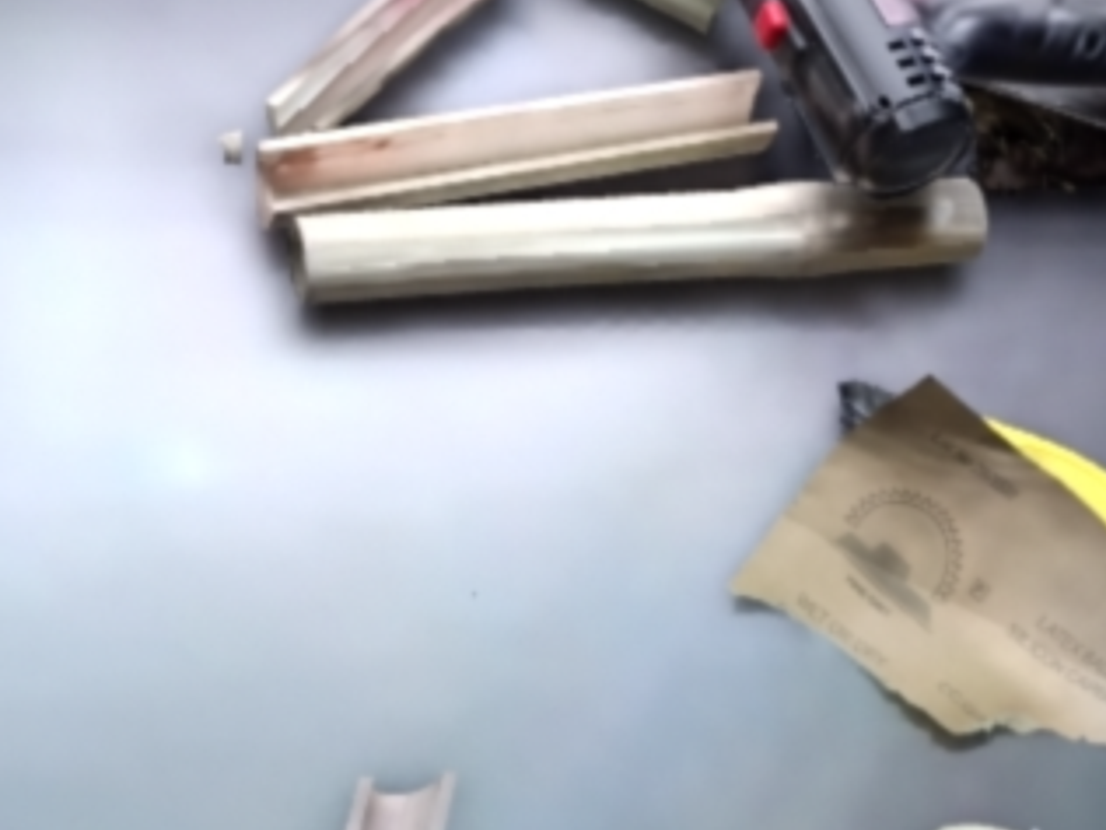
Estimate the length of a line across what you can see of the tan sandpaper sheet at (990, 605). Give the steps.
Actual size ≈ 9.5 cm
Edge pixels: (912, 703), (1078, 497)
Apparent size = √((1078 − 912)² + (703 − 497)²) = 265 px
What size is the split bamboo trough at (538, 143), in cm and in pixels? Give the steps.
Actual size ≈ 19.4 cm
Edge pixels: (256, 187), (748, 111)
Apparent size = √((748 − 256)² + (187 − 111)²) = 498 px
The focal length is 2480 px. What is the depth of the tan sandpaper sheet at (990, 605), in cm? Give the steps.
Distance = focal length × actual size ÷ apparent size = 2480 × 9.5 ÷ 265 = 88.9 cm
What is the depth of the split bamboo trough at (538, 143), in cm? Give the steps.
Distance = focal length × actual size ÷ apparent size = 2480 × 19.4 ÷ 498 = 96.6 cm
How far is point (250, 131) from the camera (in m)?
0.910
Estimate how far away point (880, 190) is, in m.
0.907
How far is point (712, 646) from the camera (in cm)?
84.0
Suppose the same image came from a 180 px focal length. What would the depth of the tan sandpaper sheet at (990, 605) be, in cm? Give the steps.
Distance = focal length × actual size ÷ apparent size = 180 × 9.5 ÷ 265 = 6.5 cm
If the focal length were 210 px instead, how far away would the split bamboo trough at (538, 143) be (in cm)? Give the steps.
Distance = focal length × actual size ÷ apparent size = 210 × 19.4 ÷ 498 = 8.2 cm
